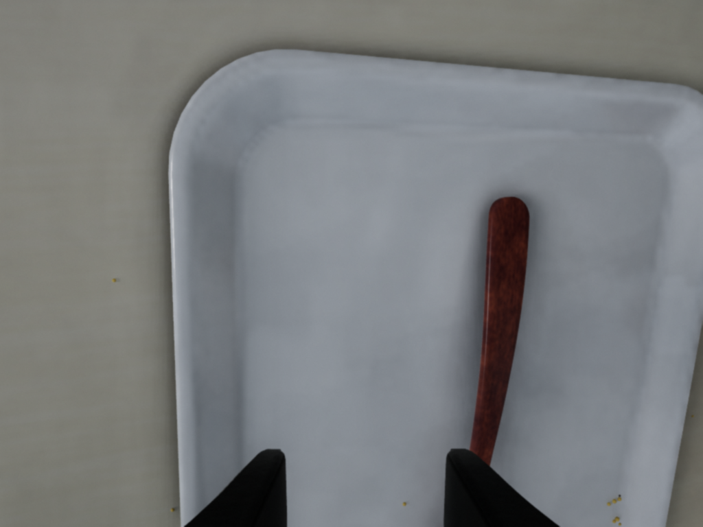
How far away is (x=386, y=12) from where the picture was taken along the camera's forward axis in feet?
0.546

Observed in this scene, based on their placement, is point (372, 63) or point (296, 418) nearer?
point (372, 63)

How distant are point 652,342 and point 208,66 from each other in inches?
7.76

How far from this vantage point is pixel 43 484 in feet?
0.533

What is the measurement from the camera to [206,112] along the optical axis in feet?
0.471

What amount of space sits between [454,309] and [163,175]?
103mm

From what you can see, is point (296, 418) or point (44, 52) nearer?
point (44, 52)

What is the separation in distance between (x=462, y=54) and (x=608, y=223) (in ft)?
0.276

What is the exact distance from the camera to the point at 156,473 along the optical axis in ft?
0.569

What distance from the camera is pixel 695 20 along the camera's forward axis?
0.676ft

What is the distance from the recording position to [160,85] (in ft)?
0.493

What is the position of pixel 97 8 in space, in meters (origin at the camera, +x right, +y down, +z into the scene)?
(-0.064, -0.064, 0.141)

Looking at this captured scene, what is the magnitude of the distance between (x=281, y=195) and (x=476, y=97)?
6.7 cm

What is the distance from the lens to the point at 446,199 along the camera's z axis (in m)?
0.182

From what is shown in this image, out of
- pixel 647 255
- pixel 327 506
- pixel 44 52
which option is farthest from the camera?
pixel 647 255

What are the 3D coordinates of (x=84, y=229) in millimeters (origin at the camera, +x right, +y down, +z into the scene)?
(-72, -9, 152)

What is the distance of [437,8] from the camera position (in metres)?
0.172
